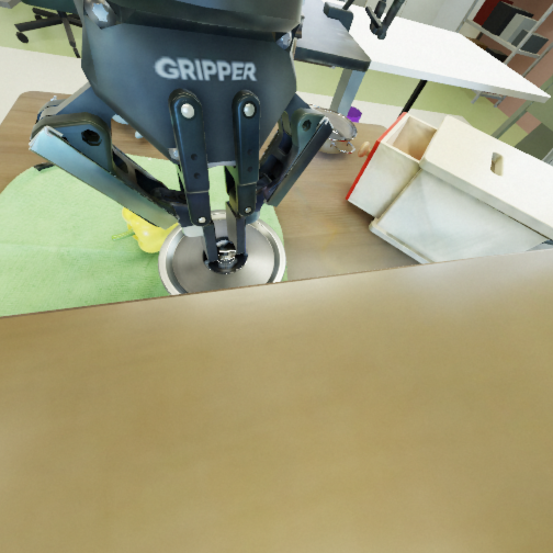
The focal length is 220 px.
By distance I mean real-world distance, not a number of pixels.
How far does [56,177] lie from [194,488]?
1.083 ft

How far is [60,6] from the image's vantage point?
0.306 m

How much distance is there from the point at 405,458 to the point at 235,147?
14.3cm

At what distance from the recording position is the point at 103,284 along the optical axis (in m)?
0.207

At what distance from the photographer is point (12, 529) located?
0.060m

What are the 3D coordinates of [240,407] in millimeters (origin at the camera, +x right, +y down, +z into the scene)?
(-11, 42, 77)

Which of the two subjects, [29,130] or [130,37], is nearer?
[130,37]

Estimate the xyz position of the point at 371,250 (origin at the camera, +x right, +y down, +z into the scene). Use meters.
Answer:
(0.128, -0.038, 0.287)

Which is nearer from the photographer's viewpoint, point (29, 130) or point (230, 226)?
point (230, 226)

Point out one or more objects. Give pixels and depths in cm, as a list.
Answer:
- box (491, 202): 19.9 cm

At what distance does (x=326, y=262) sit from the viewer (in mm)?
265

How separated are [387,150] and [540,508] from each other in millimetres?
274

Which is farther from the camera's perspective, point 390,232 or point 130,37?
point 390,232

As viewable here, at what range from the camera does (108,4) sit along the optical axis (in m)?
0.059

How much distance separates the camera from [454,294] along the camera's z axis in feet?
0.374

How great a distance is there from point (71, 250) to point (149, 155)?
16.2 cm

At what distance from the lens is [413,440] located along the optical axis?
0.271 ft

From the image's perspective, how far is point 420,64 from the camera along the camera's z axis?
2.102 feet
